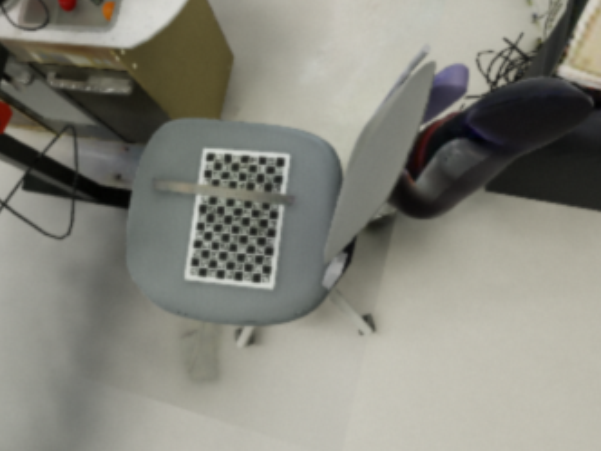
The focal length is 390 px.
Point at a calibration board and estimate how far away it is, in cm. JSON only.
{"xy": [241, 243], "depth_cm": 85.3}
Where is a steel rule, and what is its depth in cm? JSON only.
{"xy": [259, 196], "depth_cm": 85.9}
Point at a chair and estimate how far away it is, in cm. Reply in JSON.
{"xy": [163, 254], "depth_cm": 88.8}
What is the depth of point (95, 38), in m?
0.861
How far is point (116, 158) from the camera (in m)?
1.467
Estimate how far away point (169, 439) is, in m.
1.290
